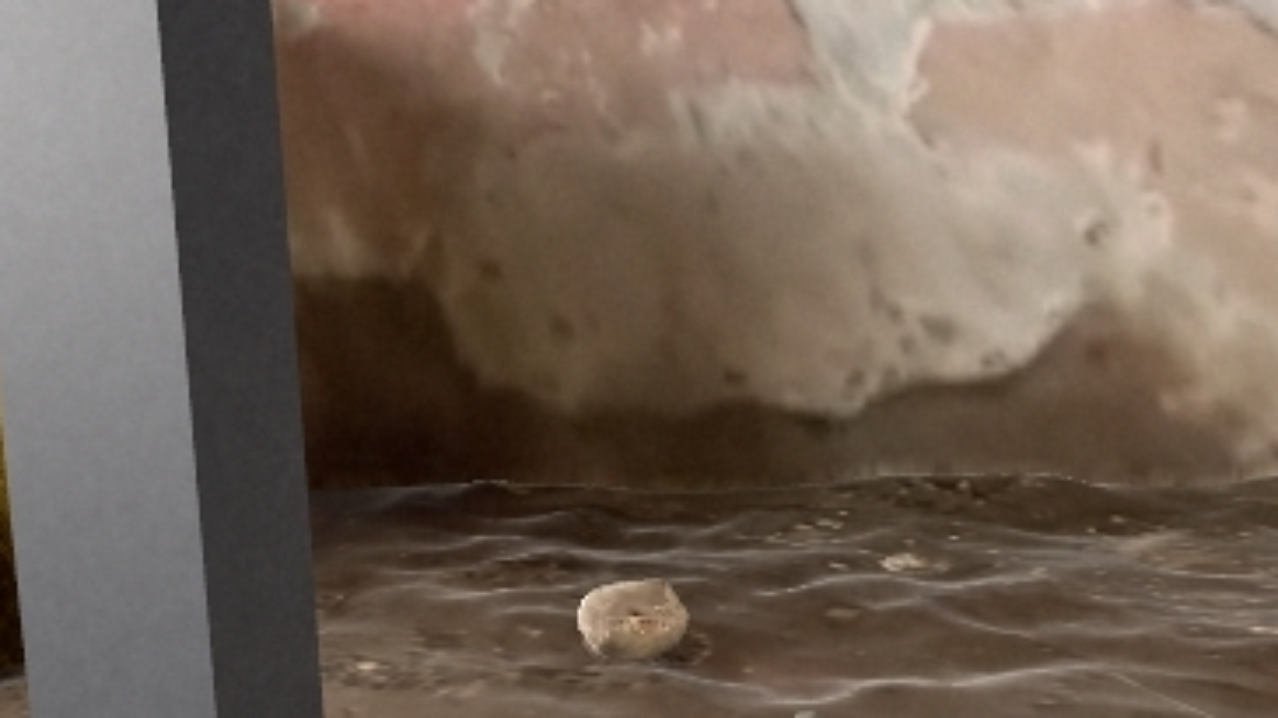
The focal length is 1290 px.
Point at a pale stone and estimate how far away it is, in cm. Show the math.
Pixel: (649, 614)
Endpoints: (578, 618), (685, 618)
Apparent size = 685 - 578 = 107 px
Physical size: about 3.6 cm
Depth = focal length * physical size / apparent size = 1290 * 3.6 / 107 = 43.4 cm
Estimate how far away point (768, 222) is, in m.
0.657
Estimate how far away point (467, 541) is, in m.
0.612
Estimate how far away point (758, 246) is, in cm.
66.1
